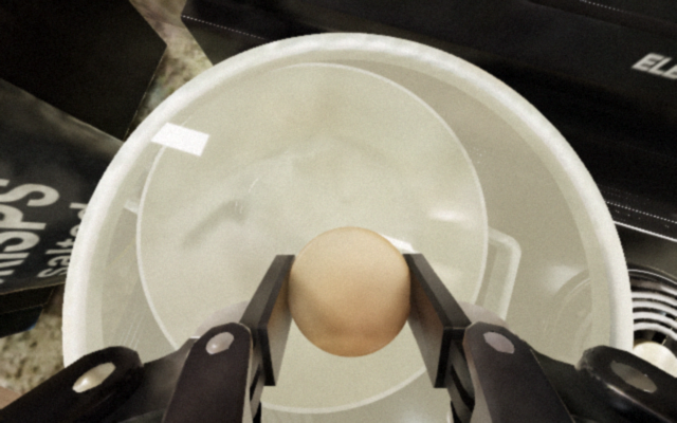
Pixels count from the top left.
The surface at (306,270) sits 76 mm from the camera.
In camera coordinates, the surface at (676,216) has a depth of 261 mm.
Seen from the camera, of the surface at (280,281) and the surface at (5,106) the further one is the surface at (5,106).
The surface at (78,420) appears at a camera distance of 33 mm.
